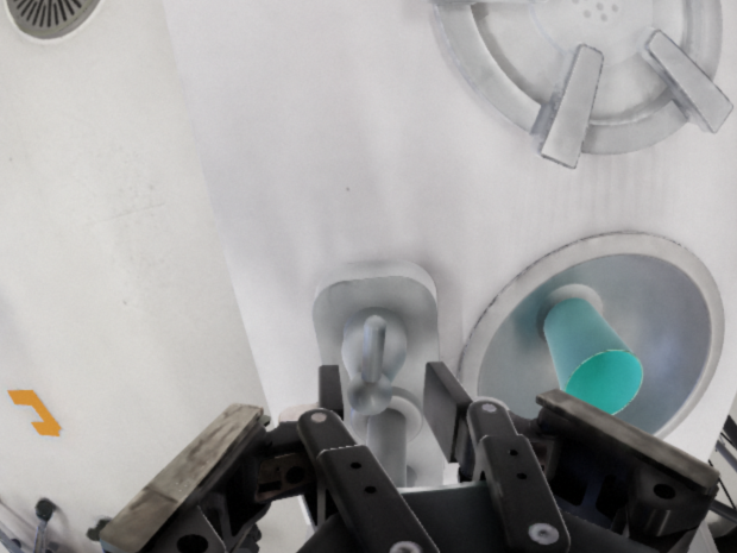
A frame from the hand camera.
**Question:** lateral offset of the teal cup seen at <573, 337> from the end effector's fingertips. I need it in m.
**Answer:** Around 0.120 m to the right.

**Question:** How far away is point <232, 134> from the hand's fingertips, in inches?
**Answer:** Close to 4.9 in.

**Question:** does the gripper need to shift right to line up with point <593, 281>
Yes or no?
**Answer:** Yes

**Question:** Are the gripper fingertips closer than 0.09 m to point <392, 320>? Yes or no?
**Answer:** Yes

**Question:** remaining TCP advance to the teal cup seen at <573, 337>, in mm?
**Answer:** It's 59 mm.

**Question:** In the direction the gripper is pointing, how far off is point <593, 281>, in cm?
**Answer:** Point <593, 281> is 9.0 cm ahead.

